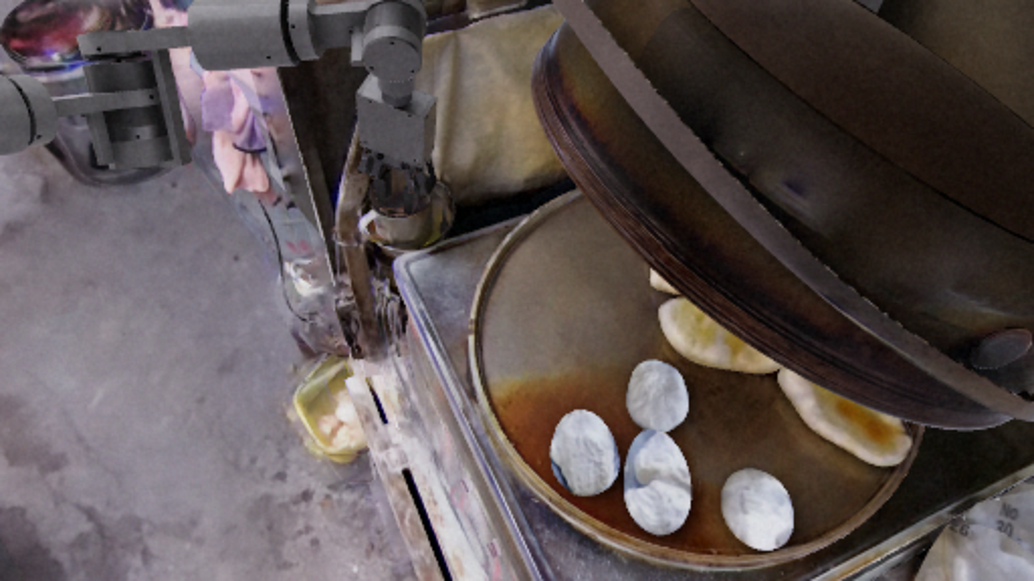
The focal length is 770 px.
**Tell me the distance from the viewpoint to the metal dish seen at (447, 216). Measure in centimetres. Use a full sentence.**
In this image, the depth of the metal dish seen at (447, 216) is roughly 121.3 cm.

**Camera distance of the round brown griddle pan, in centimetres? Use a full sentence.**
The camera depth at the round brown griddle pan is 100.2 cm.

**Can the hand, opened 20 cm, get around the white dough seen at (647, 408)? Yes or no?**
yes

